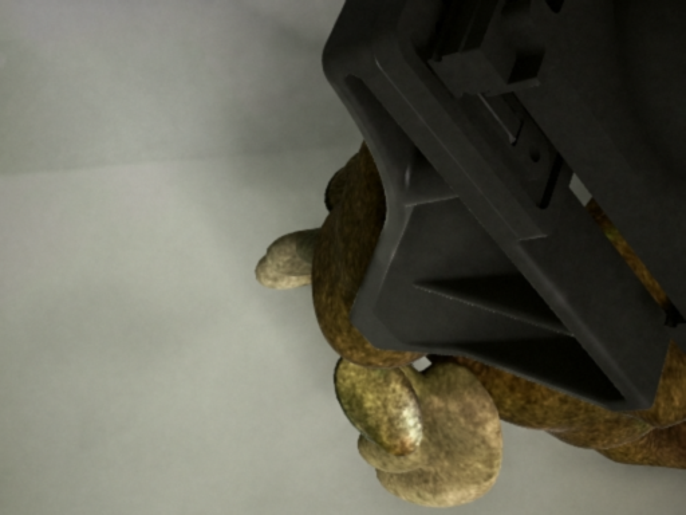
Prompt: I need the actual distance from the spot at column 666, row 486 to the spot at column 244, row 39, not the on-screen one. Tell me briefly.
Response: Roughly 22.1 centimeters.

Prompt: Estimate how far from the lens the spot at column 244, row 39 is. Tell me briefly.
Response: I'd estimate 55.6 centimeters.

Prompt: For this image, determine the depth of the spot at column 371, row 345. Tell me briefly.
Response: Around 37.2 centimeters.

